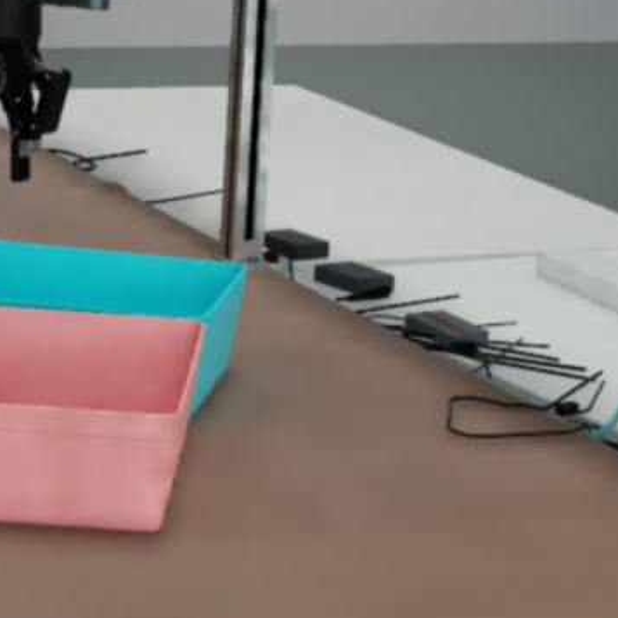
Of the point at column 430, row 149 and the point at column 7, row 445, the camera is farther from the point at column 430, row 149.
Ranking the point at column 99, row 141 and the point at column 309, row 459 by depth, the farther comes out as the point at column 99, row 141.
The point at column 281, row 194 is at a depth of 3.71m.
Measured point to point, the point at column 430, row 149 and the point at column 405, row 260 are 0.73m apart.
